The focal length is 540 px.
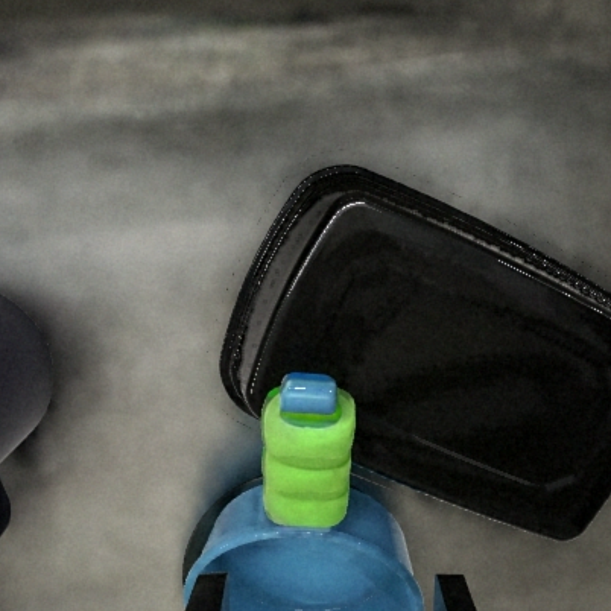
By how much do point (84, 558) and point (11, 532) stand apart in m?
0.038

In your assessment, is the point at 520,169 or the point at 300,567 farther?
the point at 300,567

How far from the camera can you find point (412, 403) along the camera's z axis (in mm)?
236

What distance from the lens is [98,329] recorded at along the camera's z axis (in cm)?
26.7

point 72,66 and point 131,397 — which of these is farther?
point 131,397

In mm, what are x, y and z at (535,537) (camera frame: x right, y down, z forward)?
(133, 134, 305)

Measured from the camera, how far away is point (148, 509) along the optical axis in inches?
11.21

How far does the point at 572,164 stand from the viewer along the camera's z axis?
0.274m

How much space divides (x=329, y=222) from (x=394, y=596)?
0.667 feet

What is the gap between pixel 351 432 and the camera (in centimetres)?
20.0

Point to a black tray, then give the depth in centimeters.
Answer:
(494, 332), 23.3 centimeters

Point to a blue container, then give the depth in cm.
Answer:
(335, 607), 30.7 cm

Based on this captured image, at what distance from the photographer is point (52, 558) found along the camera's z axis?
0.282 metres

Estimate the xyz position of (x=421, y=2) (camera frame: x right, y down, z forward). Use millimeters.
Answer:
(51, -133, 238)

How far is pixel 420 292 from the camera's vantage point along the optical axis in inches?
8.99

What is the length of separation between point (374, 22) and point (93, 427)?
23.5 cm

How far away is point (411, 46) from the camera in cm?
25.3

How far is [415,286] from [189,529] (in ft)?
0.587
